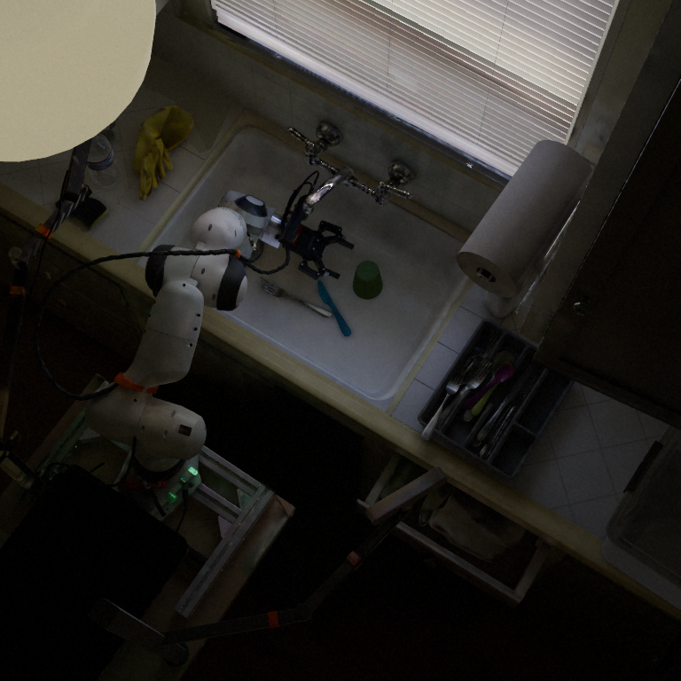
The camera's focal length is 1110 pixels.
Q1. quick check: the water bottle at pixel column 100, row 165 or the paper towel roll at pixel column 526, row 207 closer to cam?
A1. the paper towel roll

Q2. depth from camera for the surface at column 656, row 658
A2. approximately 8.1 feet

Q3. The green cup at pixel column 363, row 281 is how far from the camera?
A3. approximately 9.2 feet

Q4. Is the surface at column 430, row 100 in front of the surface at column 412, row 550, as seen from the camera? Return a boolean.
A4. true

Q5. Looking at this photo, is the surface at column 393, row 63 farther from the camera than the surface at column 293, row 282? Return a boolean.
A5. false

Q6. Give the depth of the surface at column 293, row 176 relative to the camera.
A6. approximately 9.6 feet

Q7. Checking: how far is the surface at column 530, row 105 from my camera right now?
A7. approximately 7.1 feet

